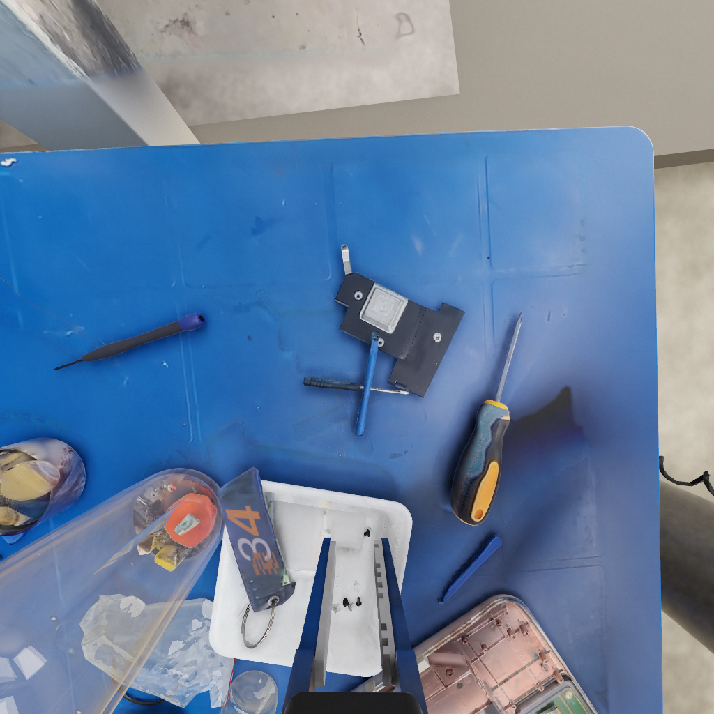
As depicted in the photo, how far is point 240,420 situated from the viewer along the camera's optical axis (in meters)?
0.178

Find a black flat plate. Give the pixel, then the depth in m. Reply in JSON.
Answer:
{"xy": [422, 349], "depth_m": 0.176}

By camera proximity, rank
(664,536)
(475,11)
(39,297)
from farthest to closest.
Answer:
(475,11) → (664,536) → (39,297)

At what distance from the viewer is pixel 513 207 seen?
178 millimetres

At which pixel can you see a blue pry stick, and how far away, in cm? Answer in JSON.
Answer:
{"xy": [360, 423], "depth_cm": 17.2}

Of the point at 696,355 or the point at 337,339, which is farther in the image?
the point at 696,355

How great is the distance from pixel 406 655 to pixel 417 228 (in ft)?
0.727

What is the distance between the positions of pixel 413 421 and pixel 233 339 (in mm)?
154

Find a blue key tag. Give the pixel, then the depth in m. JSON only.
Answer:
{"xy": [260, 533], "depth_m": 0.161}

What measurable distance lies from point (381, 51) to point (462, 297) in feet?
4.118

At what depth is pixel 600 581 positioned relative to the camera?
189 millimetres

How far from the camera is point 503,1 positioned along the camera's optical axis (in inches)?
33.13

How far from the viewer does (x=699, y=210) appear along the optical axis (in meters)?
0.963

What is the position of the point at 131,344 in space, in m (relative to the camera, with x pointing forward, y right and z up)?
(0.167, -0.164, 0.009)

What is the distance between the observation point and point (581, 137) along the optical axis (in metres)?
0.177

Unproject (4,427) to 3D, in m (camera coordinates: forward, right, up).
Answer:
(0.174, -0.268, -0.053)

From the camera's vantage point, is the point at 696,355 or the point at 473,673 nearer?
the point at 473,673

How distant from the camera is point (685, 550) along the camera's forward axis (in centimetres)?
26.5

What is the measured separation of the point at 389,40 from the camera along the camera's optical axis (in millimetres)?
836

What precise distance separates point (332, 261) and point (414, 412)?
0.134 meters
